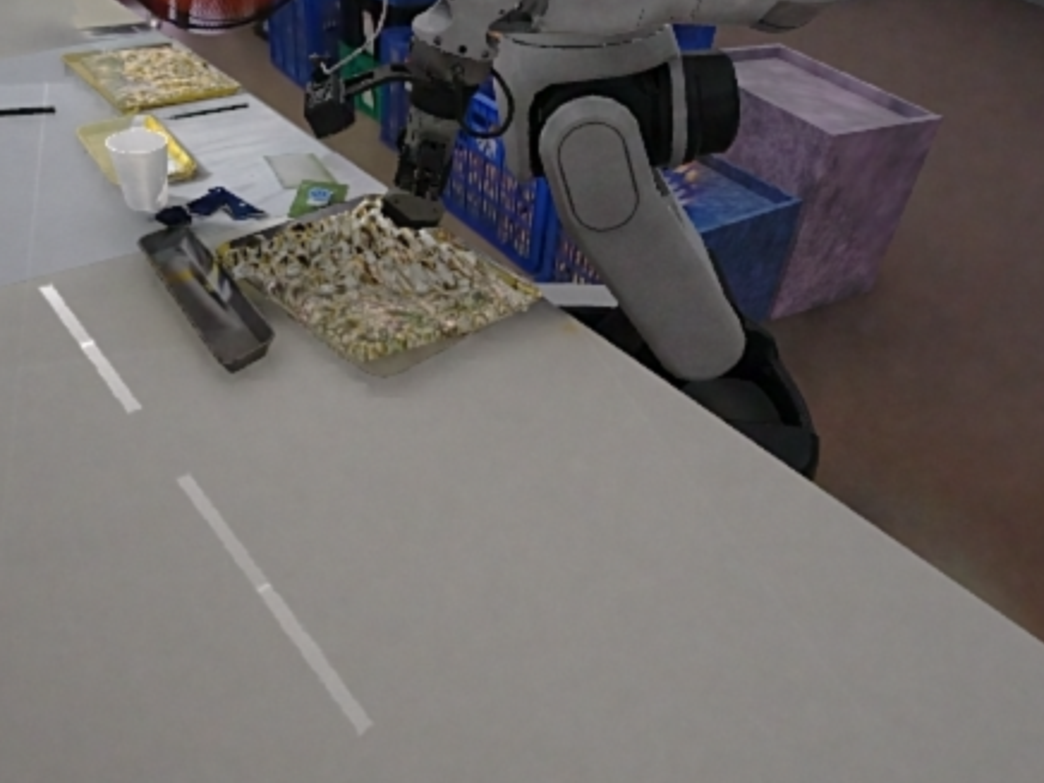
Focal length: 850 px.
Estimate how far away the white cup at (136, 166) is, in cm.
103.9
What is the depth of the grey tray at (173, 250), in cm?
92.5
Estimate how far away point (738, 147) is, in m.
2.31
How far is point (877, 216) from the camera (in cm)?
235.0
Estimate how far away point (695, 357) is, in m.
1.33
